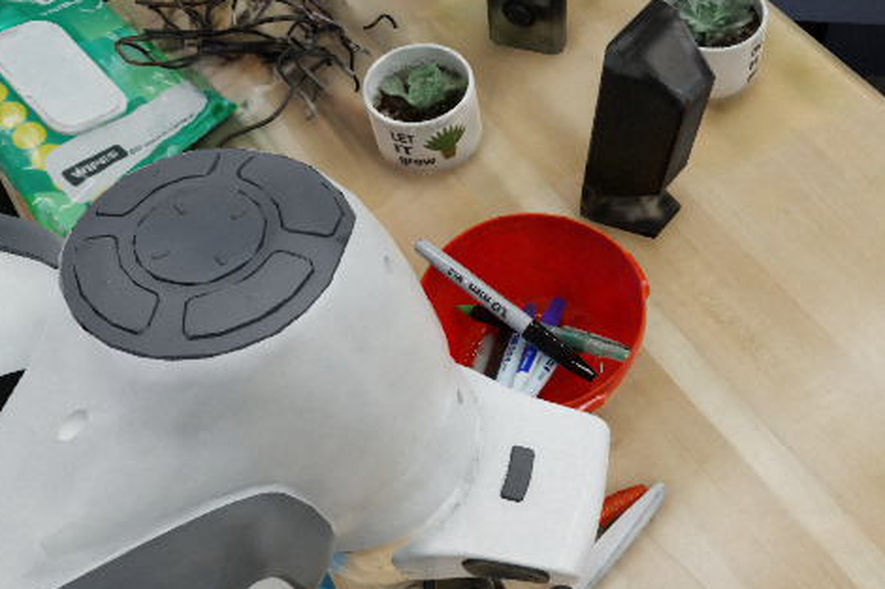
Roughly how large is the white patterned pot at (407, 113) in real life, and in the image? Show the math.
True size ≈ 9.7 cm
Edge pixels: (405, 45), (444, 171)
Size in pixels = √((444 − 405)² + (171 − 45)²) = 132 px
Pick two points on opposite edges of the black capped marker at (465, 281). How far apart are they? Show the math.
True size ≈ 8.4 cm
Edge pixels: (416, 244), (527, 327)
Size in pixels = √((527 − 416)² + (327 − 244)²) = 139 px
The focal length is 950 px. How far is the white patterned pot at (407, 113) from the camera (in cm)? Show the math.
Distance from the camera = focal length × true size ÷ size in pixels = 950 × 9.7 ÷ 132 = 69.8 cm
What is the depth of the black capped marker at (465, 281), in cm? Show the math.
Distance from the camera = focal length × true size ÷ size in pixels = 950 × 8.4 ÷ 139 = 57.4 cm
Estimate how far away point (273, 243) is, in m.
0.232
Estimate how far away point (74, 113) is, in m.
0.716
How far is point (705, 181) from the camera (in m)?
0.702
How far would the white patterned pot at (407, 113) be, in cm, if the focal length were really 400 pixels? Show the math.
Distance from the camera = focal length × true size ÷ size in pixels = 400 × 9.7 ÷ 132 = 29.4 cm
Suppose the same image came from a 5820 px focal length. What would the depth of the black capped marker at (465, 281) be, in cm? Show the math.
Distance from the camera = focal length × true size ÷ size in pixels = 5820 × 8.4 ÷ 139 = 351.7 cm
